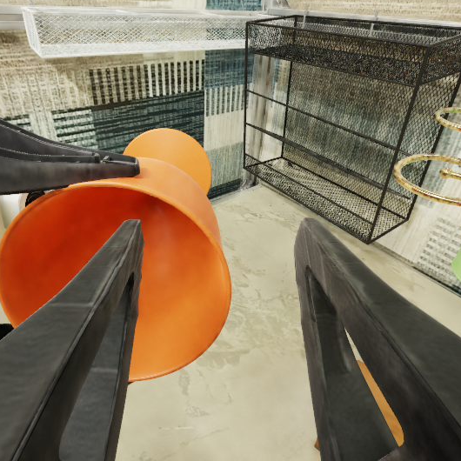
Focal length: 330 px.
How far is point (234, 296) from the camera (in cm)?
53.9
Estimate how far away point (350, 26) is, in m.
0.553
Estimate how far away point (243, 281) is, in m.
0.568
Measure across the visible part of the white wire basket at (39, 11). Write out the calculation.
True span ≈ 35.5 cm
Opposite edges: (26, 32), (245, 32)
Span in the image = 245 − 26 = 219 px
